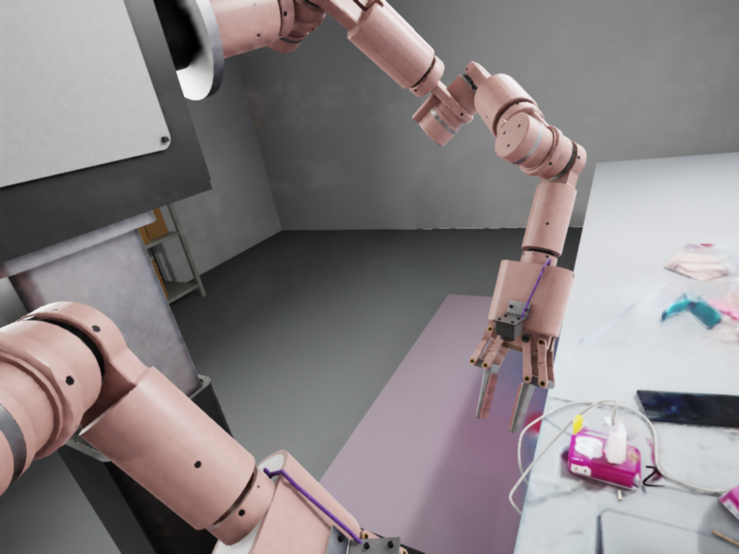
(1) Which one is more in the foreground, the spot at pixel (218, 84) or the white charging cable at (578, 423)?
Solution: spot at pixel (218, 84)
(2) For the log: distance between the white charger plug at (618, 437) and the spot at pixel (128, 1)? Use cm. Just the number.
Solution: 78.8
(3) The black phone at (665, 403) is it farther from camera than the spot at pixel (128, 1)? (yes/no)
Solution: Yes
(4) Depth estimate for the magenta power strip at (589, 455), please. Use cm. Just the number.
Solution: 64.8
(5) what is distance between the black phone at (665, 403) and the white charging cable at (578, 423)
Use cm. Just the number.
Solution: 24.7
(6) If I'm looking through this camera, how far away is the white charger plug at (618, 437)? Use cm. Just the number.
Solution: 60.4
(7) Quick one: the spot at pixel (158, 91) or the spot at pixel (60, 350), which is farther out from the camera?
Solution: spot at pixel (158, 91)
